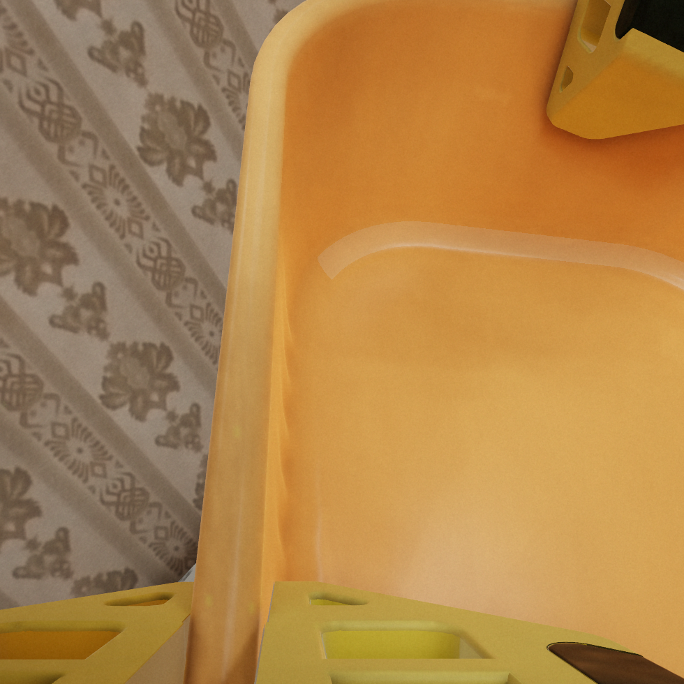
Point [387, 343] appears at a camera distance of 15.4 cm.
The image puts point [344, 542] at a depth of 12.4 cm.
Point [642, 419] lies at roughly 15.5 cm from the camera.
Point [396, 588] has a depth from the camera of 12.0 cm.
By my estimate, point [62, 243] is 43.7 cm from the camera.
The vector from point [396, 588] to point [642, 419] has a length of 7.7 cm.
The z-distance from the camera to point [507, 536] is 13.1 cm.
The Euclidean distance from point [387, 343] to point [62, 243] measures 36.2 cm.
